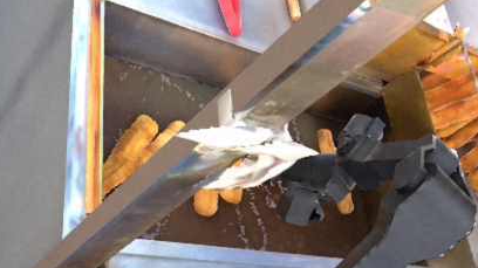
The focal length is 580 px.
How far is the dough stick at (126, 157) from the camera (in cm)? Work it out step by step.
Real span ~ 4.2 cm
Edges: (113, 149), (135, 163)
Apparent span = sqrt((135 - 113)**2 + (163 - 149)**2) = 26 px
Depth = focal length * real span / apparent span = 580 * 4.2 / 26 = 93.7 cm
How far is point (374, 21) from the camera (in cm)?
36.9
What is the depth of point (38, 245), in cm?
81.4
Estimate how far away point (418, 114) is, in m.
1.20
